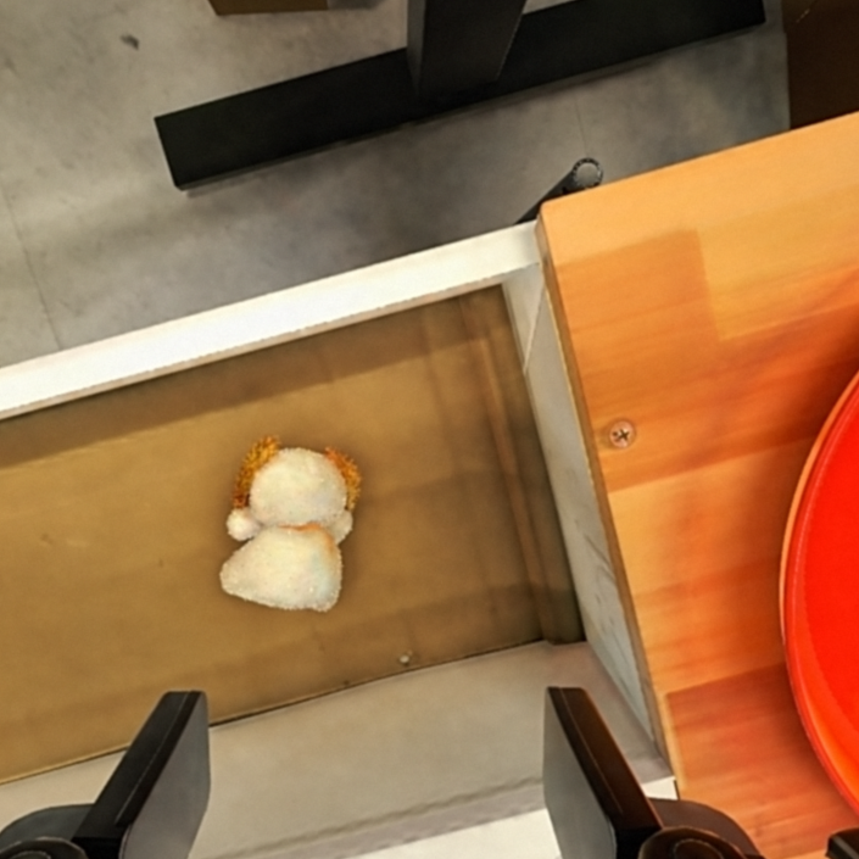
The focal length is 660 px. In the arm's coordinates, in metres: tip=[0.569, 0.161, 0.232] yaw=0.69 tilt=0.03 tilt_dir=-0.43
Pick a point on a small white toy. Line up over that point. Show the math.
Small white toy: pixel (290, 518)
Going straight down, the gripper lands at: (386, 513)
Gap right in the picture ≈ -0.033 m
Gap up in the picture ≈ 0.008 m
Picture right, in the arm's axes = (cos(yaw), sin(yaw)) = (cos(0.69), sin(0.69)) = (0.771, 0.637)
Picture up, in the arm's axes = (-sin(yaw), cos(yaw)) = (-0.637, 0.771)
Move = gap right × picture right + gap up × picture up = -0.033 × (0.771, 0.637) + 0.008 × (-0.637, 0.771) = (-0.031, -0.015) m
Target = tip + move = (0.569, 0.161) + (-0.031, -0.015) = (0.538, 0.146) m
Distance to move = √((-0.031)² + (-0.015)²) = 0.034 m
Already lined up (within 0.02 m)? 0.034 ≥ 0.02, so no
